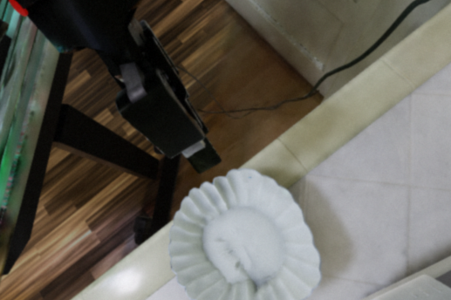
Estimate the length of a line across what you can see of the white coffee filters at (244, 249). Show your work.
Actual size: about 13.4 cm
Edge pixels: (177, 281), (305, 221)
Size in the image = sqrt((305 - 177)^2 + (281 - 221)^2) = 141 px
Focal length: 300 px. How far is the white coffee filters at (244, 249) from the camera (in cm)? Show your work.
Depth = focal length * actual size / size in the image = 300 * 13.4 / 141 = 28.5 cm
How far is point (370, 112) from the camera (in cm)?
34.4
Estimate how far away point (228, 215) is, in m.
0.319
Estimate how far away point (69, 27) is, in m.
0.153
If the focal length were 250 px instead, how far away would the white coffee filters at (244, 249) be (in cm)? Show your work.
Depth = focal length * actual size / size in the image = 250 * 13.4 / 141 = 23.8 cm
